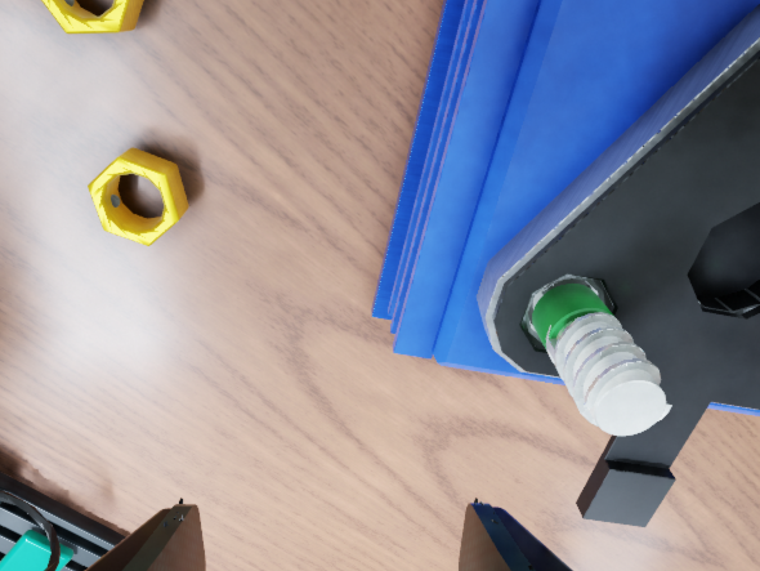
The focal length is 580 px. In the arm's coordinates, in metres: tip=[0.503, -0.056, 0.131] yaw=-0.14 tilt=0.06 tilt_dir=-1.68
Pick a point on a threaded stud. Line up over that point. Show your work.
Threaded stud: at (607, 392)
Spot straight below the gripper: (340, 215)
Offset right in the picture ≈ 0.062 m
Offset up in the picture ≈ 0.000 m
Picture right, in the arm's axes = (cos(yaw), sin(yaw)) = (cos(-0.14), sin(-0.14)) = (0.990, -0.140)
Picture up, in the arm's axes = (-sin(yaw), cos(yaw)) = (0.140, 0.990)
Move = offset right · picture right + offset up · picture up = 0.062 · (0.990, -0.140) + 0.000 · (0.140, 0.990) = (0.061, -0.009) m
Target = tip + move = (0.503, -0.056) + (0.061, -0.009) = (0.564, -0.065) m
Distance to move = √(0.061² + (-0.009)²) = 0.062 m
Lined up before the move (within 0.02 m)? 0.062 ≥ 0.02, so no
